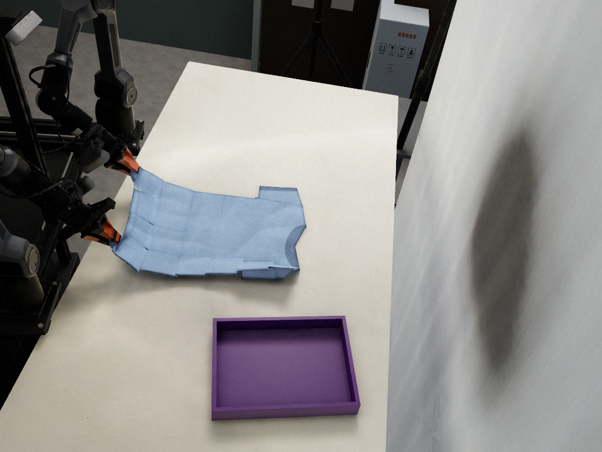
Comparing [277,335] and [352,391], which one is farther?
[277,335]

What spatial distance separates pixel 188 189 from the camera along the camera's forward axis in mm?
1456

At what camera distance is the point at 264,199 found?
1.464 metres

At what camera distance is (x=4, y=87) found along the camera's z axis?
3.573 ft

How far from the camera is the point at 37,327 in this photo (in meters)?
1.119

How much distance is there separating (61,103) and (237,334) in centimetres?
63.2

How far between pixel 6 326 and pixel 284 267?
576mm

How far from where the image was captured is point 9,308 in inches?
43.79

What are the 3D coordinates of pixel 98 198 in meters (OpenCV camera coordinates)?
(-0.881, -0.121, 2.449)

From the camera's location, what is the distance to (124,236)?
1.255 meters

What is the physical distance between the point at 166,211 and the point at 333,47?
1.774m

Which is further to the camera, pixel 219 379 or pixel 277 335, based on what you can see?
pixel 277 335

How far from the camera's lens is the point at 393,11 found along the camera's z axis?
244.1 centimetres

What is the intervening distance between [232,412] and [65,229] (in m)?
0.538

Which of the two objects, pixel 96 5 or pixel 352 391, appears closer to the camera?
pixel 352 391

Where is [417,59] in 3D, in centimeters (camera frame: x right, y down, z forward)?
(51.1, -73.4, 249.0)

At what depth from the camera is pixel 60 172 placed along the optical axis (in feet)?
4.868
